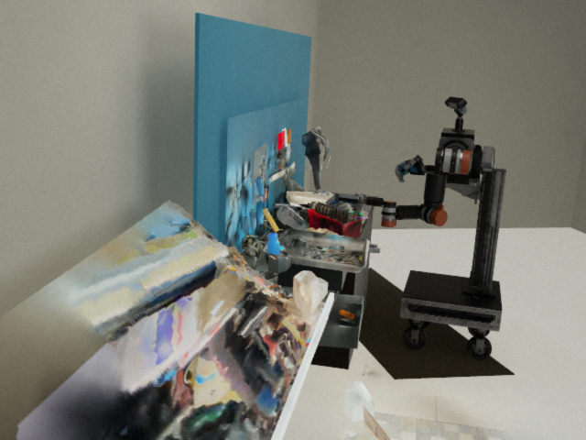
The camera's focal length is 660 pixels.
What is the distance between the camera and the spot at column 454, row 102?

3.70 m.

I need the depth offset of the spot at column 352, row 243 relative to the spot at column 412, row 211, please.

-0.65 m.

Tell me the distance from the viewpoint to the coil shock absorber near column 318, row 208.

3.35 m.

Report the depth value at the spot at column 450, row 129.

3.86 m.

